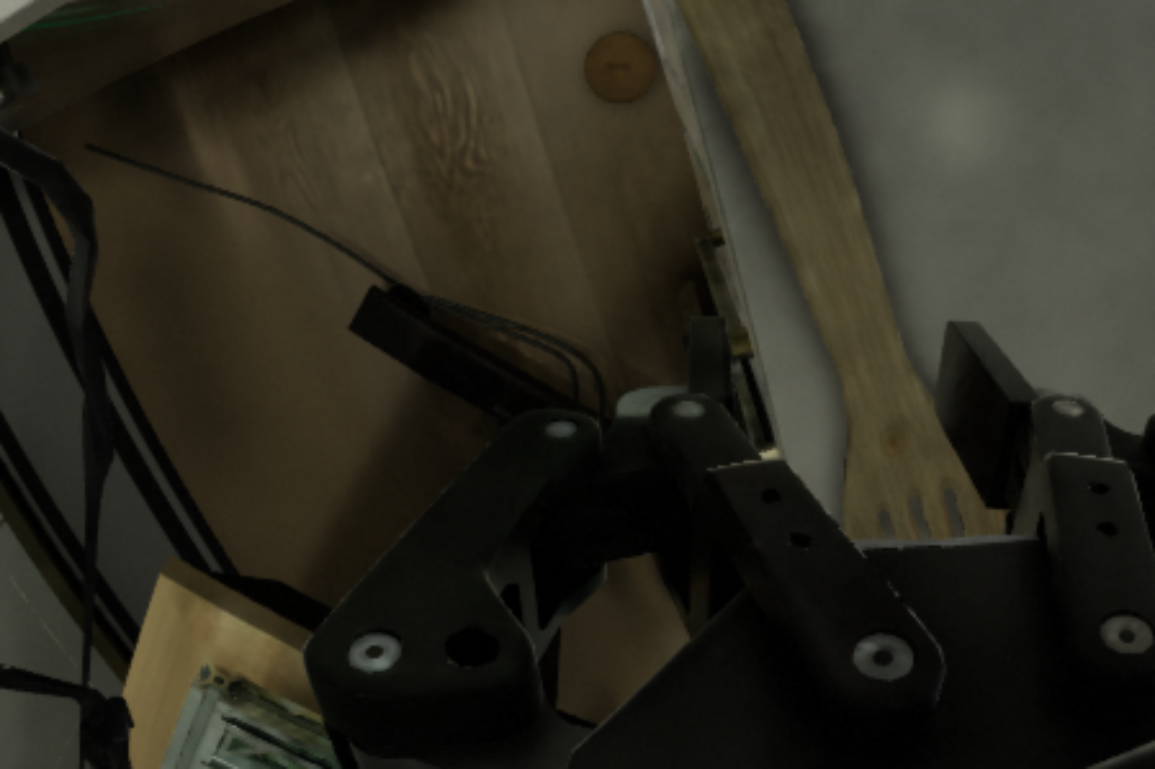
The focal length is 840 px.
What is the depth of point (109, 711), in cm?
9.1
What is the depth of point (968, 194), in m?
0.246
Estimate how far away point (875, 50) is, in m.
0.225
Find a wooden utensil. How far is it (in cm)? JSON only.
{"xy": [780, 81], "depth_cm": 22.0}
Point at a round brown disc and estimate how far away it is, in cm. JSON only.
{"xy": [610, 78], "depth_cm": 109.2}
